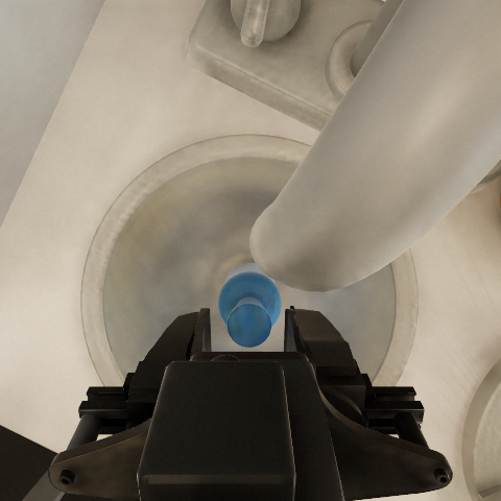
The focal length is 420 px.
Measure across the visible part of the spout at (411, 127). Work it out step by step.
Real size ≈ 1.8 cm
Opposite edges: (353, 81), (478, 181)
Size in the image = √((478 − 353)² + (181 − 81)²) = 160 px
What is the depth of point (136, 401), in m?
0.114
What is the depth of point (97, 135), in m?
0.202
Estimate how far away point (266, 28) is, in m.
0.169
